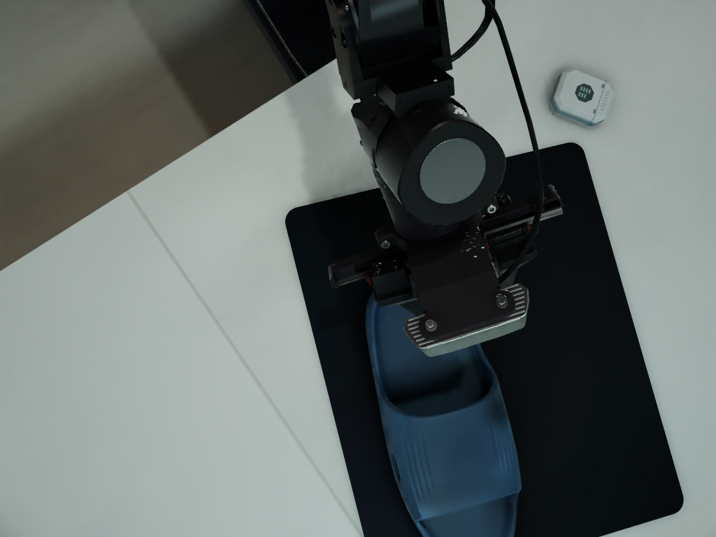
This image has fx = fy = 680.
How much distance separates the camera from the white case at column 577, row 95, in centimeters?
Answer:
64.9 centimetres
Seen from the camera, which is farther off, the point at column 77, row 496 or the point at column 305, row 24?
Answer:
the point at column 305, row 24
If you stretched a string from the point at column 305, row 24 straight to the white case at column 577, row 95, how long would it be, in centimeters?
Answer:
76.8 centimetres
